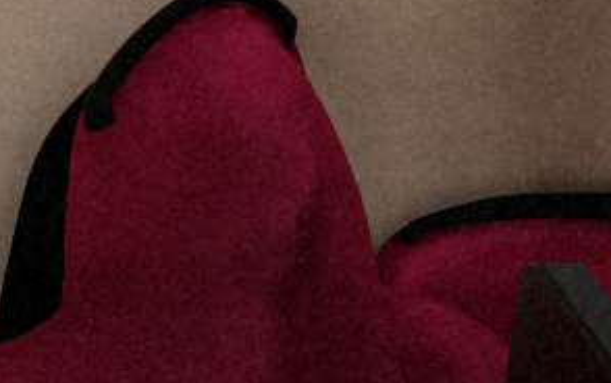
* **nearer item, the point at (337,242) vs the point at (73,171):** point at (337,242)
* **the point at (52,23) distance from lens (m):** 0.219
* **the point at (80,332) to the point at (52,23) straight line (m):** 0.096
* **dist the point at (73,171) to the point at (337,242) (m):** 0.051
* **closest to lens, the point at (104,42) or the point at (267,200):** point at (267,200)
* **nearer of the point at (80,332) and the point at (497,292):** point at (80,332)
